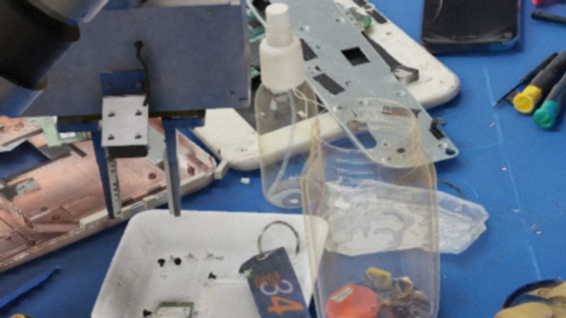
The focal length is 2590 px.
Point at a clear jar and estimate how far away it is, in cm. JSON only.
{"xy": [366, 253], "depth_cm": 150.0}
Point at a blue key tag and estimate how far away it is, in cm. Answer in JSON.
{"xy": [276, 307], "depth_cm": 155.6}
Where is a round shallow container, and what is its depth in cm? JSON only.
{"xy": [529, 317], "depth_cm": 152.1}
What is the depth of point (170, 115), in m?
1.55
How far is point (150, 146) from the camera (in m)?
1.74
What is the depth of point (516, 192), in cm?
168.4
